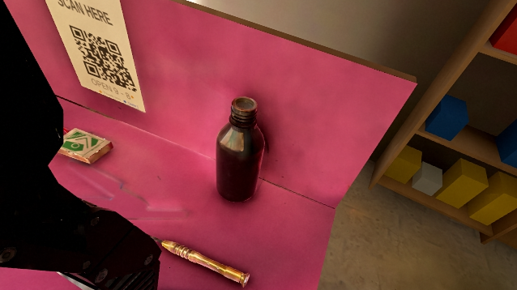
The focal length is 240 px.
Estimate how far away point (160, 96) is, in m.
0.295
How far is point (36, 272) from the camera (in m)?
0.213
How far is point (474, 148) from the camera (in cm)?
107.0
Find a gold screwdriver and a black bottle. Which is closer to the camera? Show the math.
Gold screwdriver: at (220, 267), depth: about 23.4 cm
Black bottle: at (238, 187), depth: about 27.4 cm
Comparison: 23.4 < 27.4
Closer to the camera: gold screwdriver
